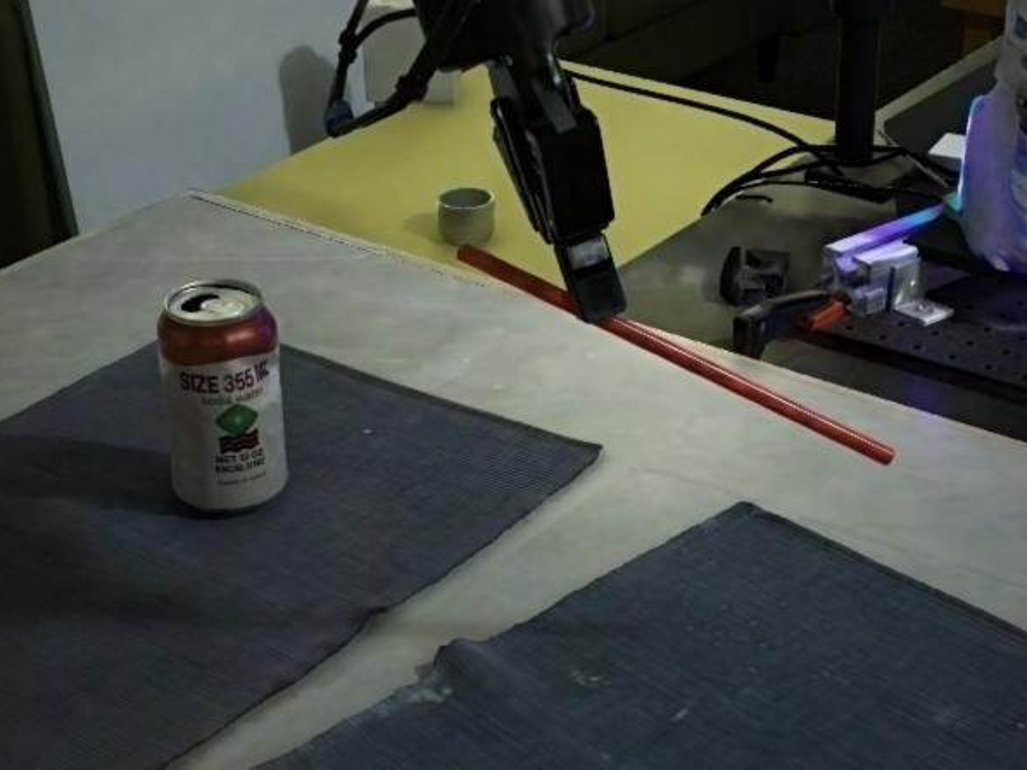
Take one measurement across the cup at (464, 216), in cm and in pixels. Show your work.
Physical span ≈ 6.2 cm
Opposite edges: (438, 216), (495, 216)
Apparent span = 495 − 438 = 57 px
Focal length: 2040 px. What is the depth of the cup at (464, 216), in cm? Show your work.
Distance = focal length × physical span / apparent span = 2040 × 6.2 / 57 = 221.9 cm
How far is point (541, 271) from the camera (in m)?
2.154
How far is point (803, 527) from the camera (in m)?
1.121
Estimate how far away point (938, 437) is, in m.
1.211
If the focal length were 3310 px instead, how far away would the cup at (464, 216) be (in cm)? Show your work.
Distance = focal length × physical span / apparent span = 3310 × 6.2 / 57 = 360.0 cm
